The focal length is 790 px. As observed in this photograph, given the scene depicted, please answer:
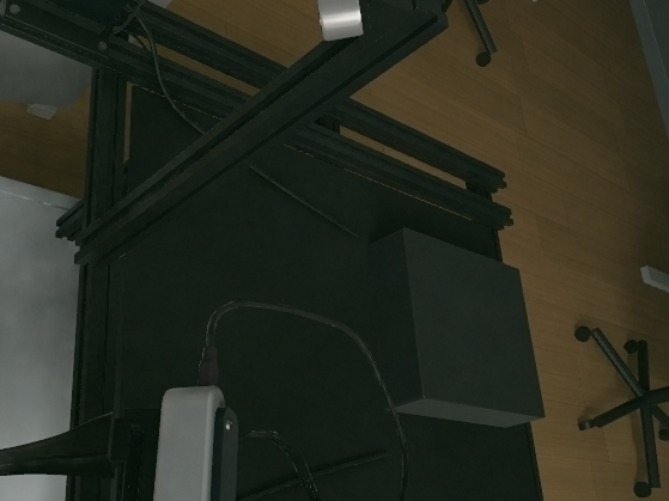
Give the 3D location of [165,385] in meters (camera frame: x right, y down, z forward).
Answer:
(-0.170, 0.136, 0.793)

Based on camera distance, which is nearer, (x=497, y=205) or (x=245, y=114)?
(x=245, y=114)

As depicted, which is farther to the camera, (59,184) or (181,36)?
(59,184)

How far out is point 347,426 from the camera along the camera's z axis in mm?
943

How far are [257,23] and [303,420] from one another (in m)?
1.68

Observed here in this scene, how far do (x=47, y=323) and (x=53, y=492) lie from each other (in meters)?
0.24

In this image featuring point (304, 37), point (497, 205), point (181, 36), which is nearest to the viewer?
point (181, 36)

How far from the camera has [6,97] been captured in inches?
63.67

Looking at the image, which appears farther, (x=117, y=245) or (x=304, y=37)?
(x=304, y=37)

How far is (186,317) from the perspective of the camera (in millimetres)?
839

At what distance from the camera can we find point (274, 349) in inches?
35.74

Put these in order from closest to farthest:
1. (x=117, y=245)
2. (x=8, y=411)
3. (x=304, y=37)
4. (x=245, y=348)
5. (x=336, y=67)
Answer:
(x=336, y=67), (x=117, y=245), (x=245, y=348), (x=8, y=411), (x=304, y=37)

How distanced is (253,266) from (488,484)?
0.46 meters

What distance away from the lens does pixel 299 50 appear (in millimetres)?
2423

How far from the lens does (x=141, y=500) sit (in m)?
0.39

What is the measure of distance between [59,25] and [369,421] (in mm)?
572

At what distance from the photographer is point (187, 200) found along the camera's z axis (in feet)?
2.22

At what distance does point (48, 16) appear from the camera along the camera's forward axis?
0.82 metres

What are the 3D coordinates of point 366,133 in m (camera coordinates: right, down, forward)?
(0.048, -0.174, 1.177)

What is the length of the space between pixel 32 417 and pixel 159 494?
2.829 feet

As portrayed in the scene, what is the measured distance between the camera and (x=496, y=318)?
43.91 inches

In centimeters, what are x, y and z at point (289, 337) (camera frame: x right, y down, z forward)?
(-5.4, 10.3, 93.0)

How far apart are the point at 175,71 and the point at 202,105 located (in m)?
0.06
